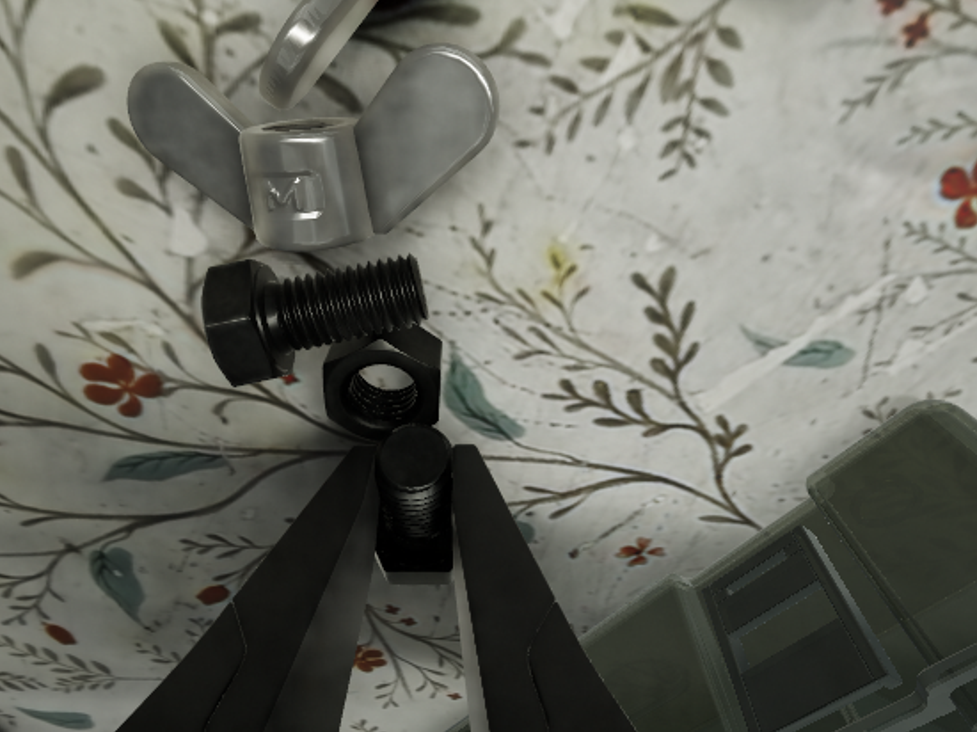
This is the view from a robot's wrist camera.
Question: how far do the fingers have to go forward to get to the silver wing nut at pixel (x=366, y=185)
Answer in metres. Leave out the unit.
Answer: 0.005

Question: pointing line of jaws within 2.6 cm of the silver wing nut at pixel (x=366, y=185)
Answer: No

